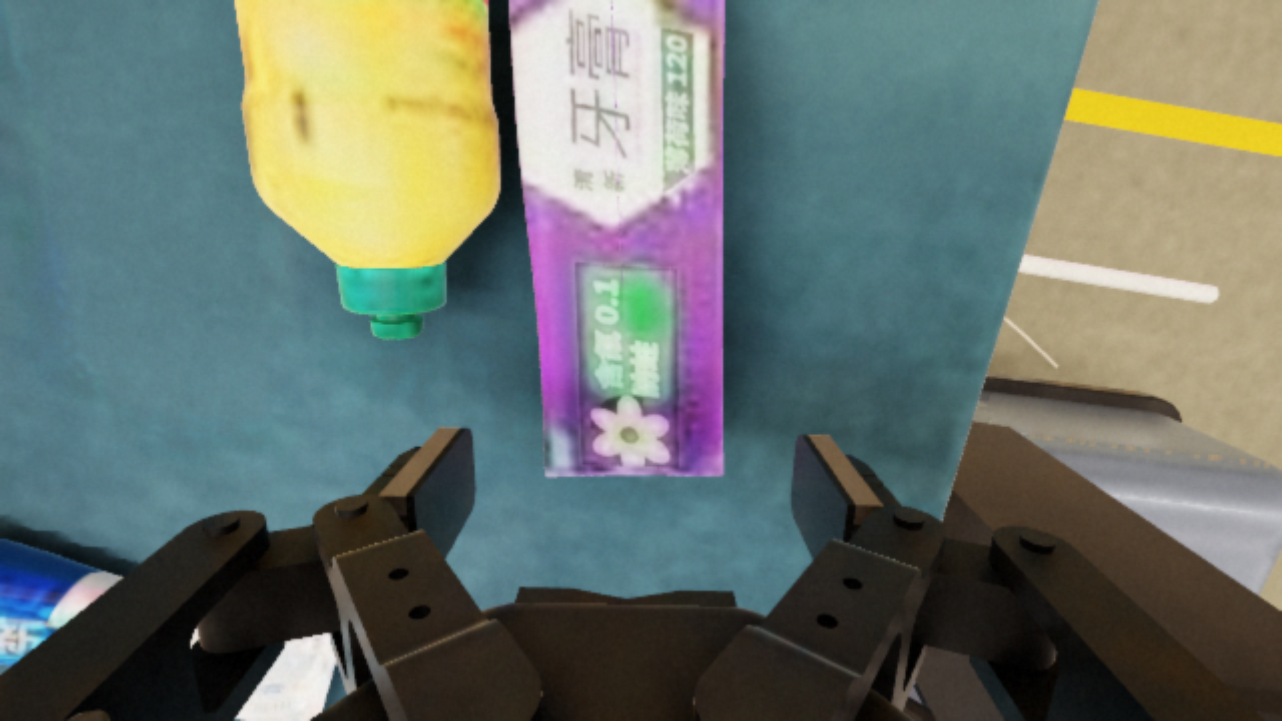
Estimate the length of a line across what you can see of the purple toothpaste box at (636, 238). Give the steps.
Physical span ≈ 5.1 cm
Endpoints: (528, 238), (723, 238)
Apparent span = 723 − 528 = 195 px
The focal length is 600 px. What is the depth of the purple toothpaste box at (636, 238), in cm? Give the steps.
Depth = focal length × physical span / apparent span = 600 × 5.1 / 195 = 15.7 cm
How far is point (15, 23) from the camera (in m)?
0.183
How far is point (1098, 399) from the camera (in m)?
0.788
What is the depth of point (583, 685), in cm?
6.8
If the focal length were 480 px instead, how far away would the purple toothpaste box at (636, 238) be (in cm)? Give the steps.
Depth = focal length × physical span / apparent span = 480 × 5.1 / 195 = 12.6 cm
